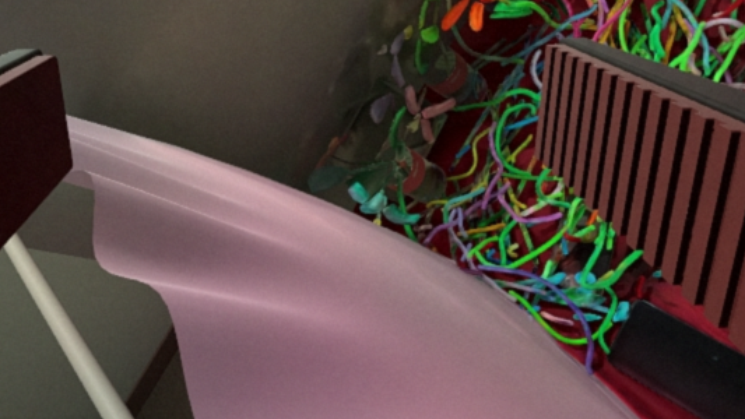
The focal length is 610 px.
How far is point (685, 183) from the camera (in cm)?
7.0
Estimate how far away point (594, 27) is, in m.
0.76
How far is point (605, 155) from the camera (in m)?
0.09
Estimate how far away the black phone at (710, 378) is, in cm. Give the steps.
Actual size ≈ 7.6 cm
Edge pixels: (691, 413), (729, 346)
Size in pixels = √((729 − 691)² + (413 − 346)²) = 77 px
Depth = focal length × actual size / size in pixels = 610 × 7.6 / 77 = 60.2 cm
